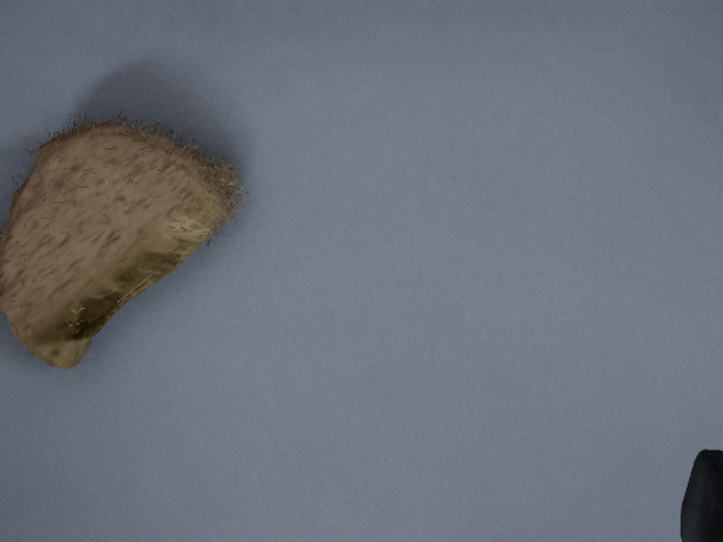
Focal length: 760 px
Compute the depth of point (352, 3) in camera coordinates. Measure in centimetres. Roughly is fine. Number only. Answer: 29
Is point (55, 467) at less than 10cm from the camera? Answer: No.
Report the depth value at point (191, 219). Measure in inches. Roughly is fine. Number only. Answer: 10
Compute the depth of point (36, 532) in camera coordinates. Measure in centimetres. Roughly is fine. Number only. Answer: 28
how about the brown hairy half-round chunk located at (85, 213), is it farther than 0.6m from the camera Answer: No.
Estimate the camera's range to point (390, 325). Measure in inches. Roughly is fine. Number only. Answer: 12
